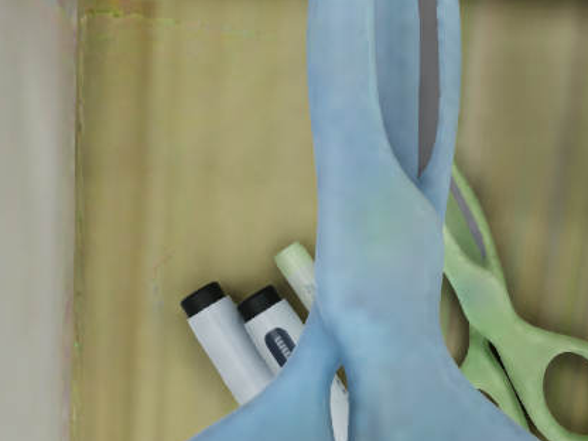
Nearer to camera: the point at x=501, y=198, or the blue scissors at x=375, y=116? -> That's the blue scissors at x=375, y=116.
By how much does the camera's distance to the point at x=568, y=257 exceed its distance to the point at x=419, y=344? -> That's about 15.9 centimetres.
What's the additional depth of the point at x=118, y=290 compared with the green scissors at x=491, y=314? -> The point at x=118, y=290 sits 5.3 centimetres further back.
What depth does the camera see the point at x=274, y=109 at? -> It's roughly 28.2 centimetres from the lens.
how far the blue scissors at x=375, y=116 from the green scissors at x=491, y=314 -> That's roughly 16.5 centimetres.
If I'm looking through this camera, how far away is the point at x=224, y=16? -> Depth: 28.3 centimetres.
